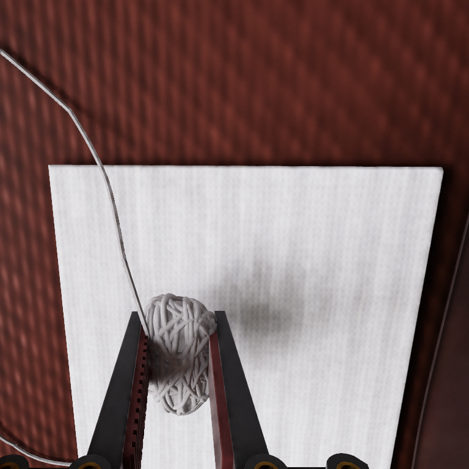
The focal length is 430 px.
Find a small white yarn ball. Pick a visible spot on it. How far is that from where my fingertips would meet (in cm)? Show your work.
Where the fingertips would meet: at (178, 339), depth: about 18.0 cm
Small white yarn ball: at (176, 365), depth: about 16.4 cm
Ahead = object depth - fingertip depth = 16.4 - 18.0 = -1.6 cm
Right of the fingertips: about -0.1 cm
Down from the fingertips: about 0.6 cm
Distance = sqrt(ahead^2 + right^2 + down^2) = sqrt((-1.6)^2 + (-0.1)^2 + 0.6^2) = 1.7 cm
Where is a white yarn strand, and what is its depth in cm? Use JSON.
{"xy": [112, 204], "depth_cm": 16.9}
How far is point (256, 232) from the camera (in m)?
0.19
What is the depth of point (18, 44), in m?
0.18
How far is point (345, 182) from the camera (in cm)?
18.0
